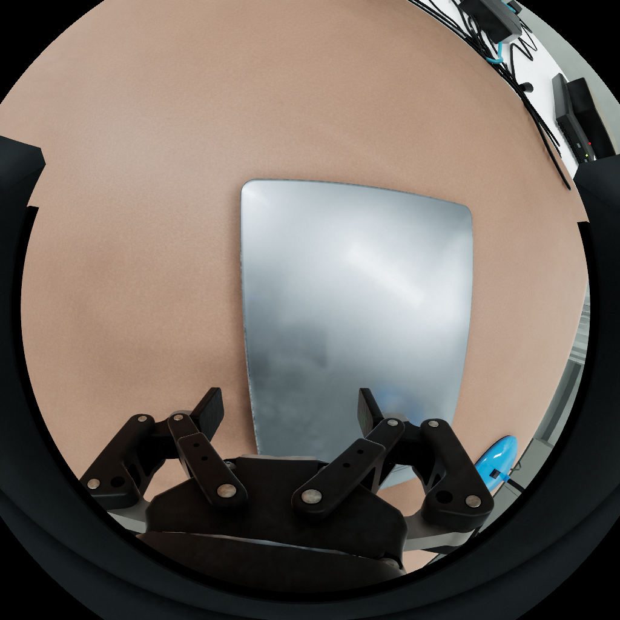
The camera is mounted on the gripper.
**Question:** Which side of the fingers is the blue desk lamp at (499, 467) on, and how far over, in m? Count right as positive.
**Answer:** +0.325

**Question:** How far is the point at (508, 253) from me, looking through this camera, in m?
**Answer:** 0.243

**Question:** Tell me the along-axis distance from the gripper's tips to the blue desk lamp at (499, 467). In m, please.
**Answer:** 0.084

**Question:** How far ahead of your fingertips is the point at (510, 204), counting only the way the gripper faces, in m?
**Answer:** 0.099

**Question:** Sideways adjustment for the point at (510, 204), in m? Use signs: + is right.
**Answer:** +0.268

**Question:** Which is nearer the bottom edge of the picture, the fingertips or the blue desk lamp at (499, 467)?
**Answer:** the blue desk lamp at (499, 467)

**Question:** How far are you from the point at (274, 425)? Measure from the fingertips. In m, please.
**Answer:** 0.046

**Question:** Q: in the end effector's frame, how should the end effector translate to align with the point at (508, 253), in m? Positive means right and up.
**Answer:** +0.256, +0.111

